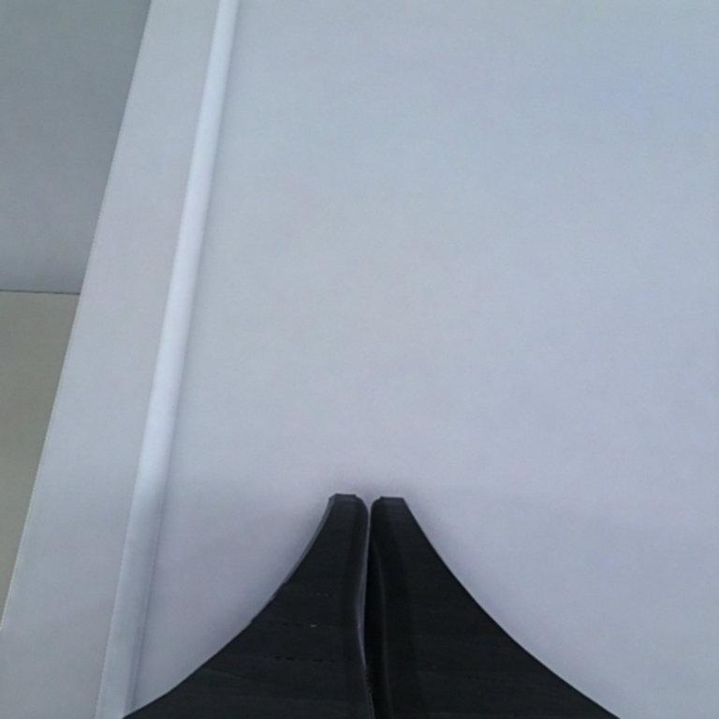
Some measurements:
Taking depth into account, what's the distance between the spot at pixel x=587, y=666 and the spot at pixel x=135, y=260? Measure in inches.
4.6 inches
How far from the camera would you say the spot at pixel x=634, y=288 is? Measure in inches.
5.9 inches
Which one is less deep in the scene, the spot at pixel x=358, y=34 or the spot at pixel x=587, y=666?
the spot at pixel x=587, y=666
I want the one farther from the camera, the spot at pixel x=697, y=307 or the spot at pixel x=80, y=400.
the spot at pixel x=697, y=307
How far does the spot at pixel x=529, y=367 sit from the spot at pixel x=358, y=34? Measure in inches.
4.2 inches
